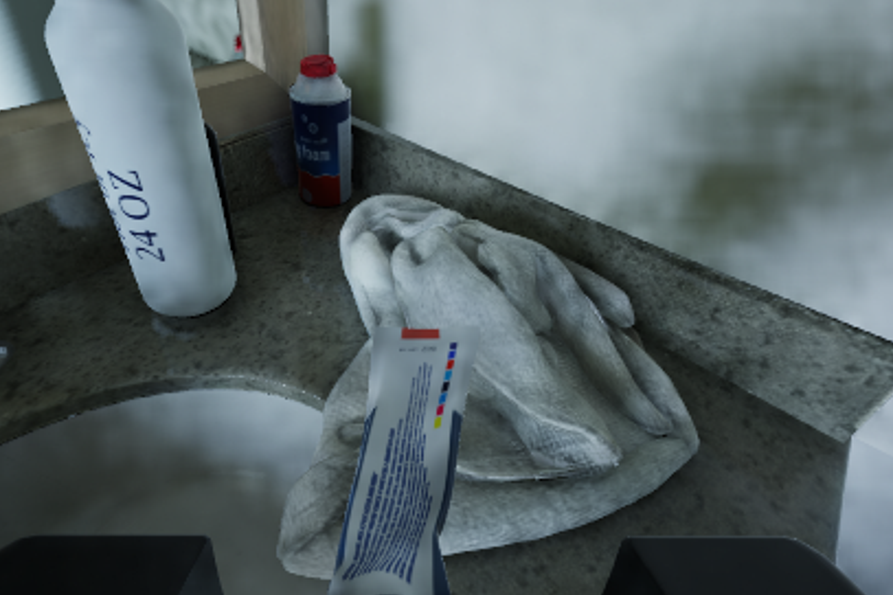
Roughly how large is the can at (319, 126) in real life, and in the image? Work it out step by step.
True size ~ 13.6 cm
Endpoints: (319, 79), (319, 208)
Size in pixels = 208 - 79 = 129 px
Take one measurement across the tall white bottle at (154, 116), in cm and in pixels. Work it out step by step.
True size ~ 7.1 cm
Endpoints: (85, 143), (197, 101)
Size in pixels = sqrt((197 - 85)**2 + (143 - 101)**2) = 120 px
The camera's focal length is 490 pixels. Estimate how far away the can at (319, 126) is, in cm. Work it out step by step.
Depth = focal length * true size / size in pixels = 490 * 13.6 / 129 = 51.7 cm
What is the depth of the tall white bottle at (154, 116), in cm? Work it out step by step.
Depth = focal length * true size / size in pixels = 490 * 7.1 / 120 = 29.0 cm
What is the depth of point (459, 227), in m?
0.38
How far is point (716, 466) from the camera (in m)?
0.33
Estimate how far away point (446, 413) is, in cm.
19.0
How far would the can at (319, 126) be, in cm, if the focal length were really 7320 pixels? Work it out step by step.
Depth = focal length * true size / size in pixels = 7320 * 13.6 / 129 = 771.7 cm
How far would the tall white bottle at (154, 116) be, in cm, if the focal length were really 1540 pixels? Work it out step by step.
Depth = focal length * true size / size in pixels = 1540 * 7.1 / 120 = 91.1 cm
